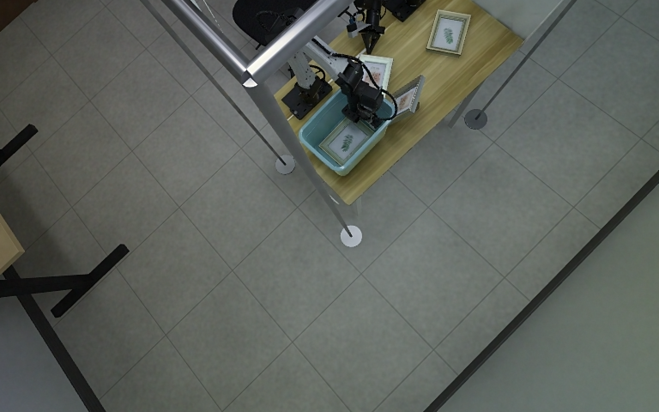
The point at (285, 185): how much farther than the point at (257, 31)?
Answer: about 1.1 ft
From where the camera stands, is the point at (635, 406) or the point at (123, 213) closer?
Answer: the point at (635, 406)
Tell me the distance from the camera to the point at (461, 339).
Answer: about 5.6 ft
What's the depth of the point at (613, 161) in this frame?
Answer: about 5.8 ft
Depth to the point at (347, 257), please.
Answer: about 6.1 ft
